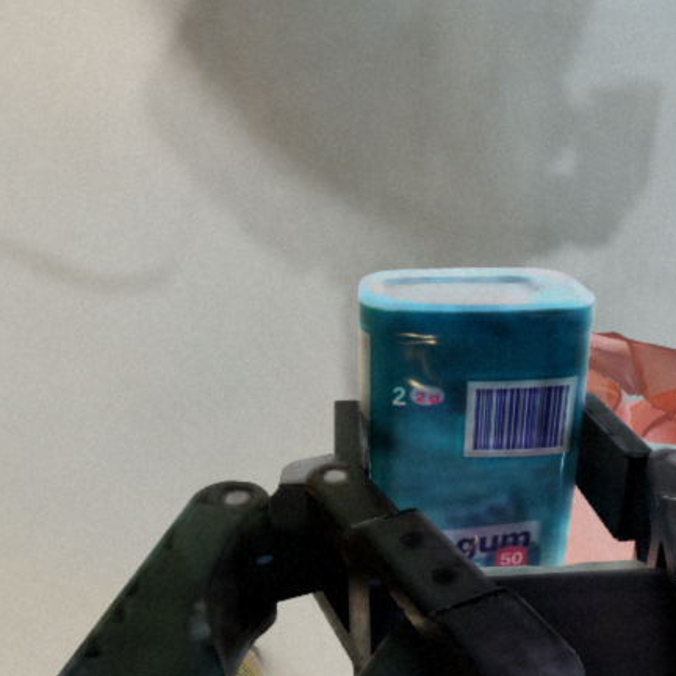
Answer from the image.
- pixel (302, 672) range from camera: 11.2 inches.
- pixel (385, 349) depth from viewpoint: 5.6 inches.
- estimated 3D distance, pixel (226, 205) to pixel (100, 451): 4.5 inches.
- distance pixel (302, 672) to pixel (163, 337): 6.6 inches.
